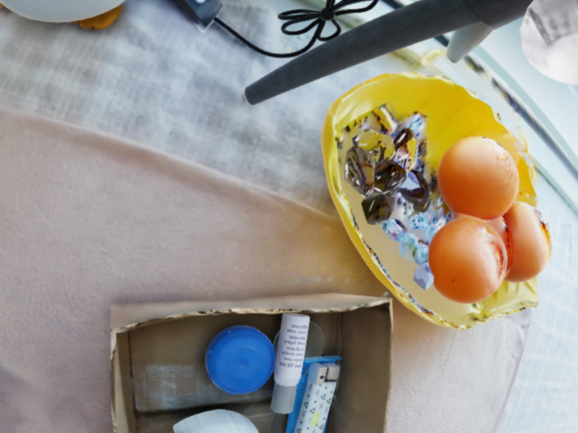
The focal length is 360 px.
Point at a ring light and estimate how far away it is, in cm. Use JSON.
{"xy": [563, 51], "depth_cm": 10.0}
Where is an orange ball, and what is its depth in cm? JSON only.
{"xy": [469, 250], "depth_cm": 23.5}
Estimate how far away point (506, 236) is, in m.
0.255
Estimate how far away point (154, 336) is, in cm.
23.7
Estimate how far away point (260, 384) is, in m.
0.246
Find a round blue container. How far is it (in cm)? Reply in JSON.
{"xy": [253, 355], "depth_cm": 24.3}
